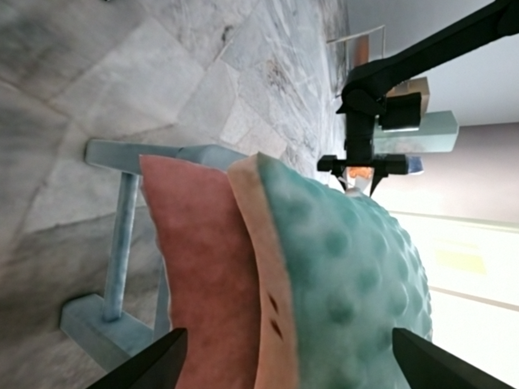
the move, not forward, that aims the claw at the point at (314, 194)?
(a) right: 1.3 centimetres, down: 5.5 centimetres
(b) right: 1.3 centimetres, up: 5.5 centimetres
b
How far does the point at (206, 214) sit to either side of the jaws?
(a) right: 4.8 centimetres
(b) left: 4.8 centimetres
b
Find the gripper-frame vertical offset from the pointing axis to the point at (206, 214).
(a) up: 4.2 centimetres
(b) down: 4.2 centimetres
a
